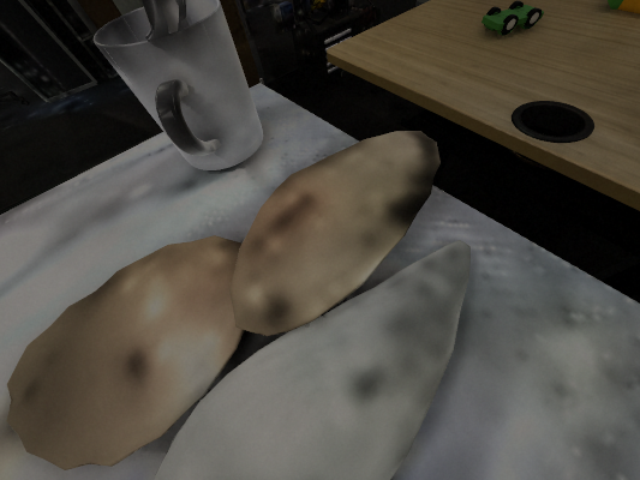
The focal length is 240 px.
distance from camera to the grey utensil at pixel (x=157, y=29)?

0.114 metres

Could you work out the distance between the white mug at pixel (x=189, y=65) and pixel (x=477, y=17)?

0.711 metres

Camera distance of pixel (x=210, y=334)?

0.106 metres

